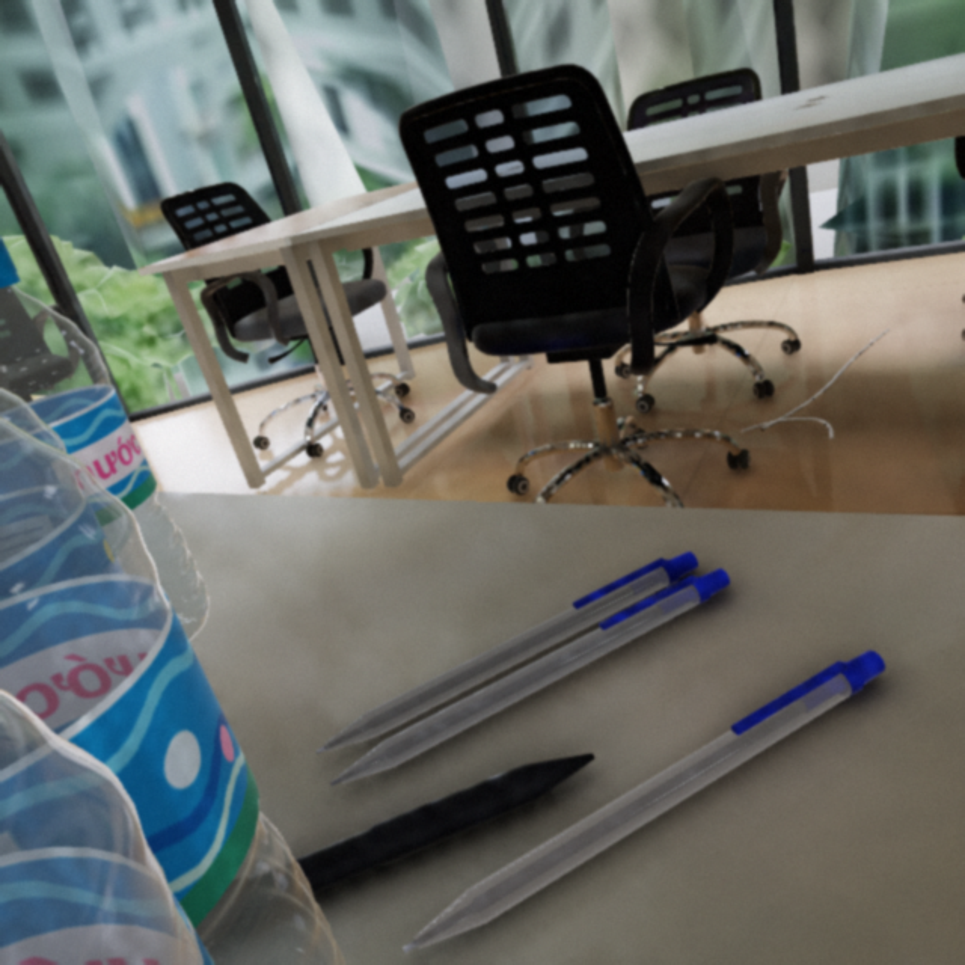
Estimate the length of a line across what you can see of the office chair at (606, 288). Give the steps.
Physical size ~ 62.1 cm
Edges: (440, 318), (730, 266)
Apparent size = sqrt((730 - 440)**2 + (318 - 266)**2) = 295 px
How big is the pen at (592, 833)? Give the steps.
Physical size ~ 13.9 cm
Edges: (404, 951), (878, 656)
Apparent size = sqrt((878 - 404)**2 + (951 - 656)**2) = 558 px
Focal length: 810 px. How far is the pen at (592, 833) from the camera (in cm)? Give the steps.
Depth = focal length * physical size / apparent size = 810 * 13.9 / 558 = 20.2 cm
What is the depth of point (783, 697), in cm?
20.6
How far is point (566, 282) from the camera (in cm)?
160.5
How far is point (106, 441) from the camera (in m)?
0.287
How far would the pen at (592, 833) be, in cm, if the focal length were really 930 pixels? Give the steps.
Depth = focal length * physical size / apparent size = 930 * 13.9 / 558 = 23.2 cm
